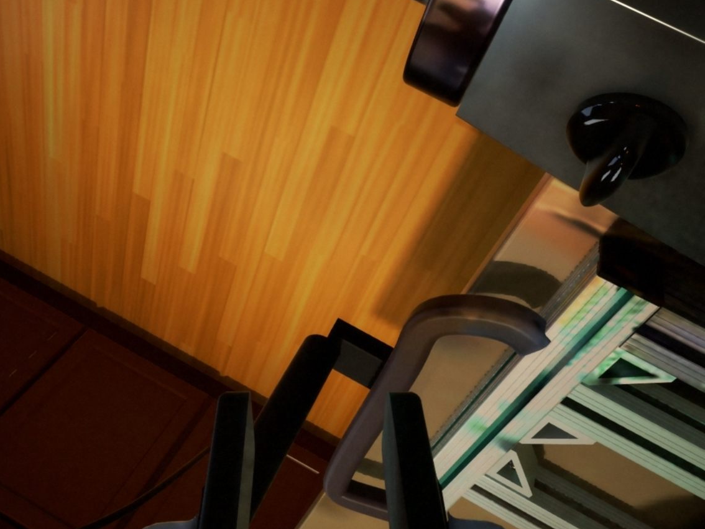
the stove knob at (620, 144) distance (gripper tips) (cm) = 17.4
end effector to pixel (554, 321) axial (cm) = 18.8
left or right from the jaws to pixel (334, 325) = right
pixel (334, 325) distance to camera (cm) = 51.1
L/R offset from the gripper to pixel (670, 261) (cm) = right: 20.8
